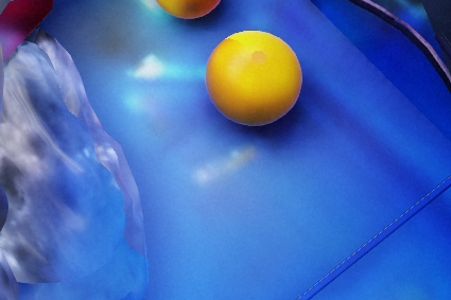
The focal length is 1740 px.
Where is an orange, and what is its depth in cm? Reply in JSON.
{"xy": [254, 71], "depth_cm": 87.6}
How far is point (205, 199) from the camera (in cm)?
88.6
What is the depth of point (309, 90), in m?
0.915
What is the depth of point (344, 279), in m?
0.870
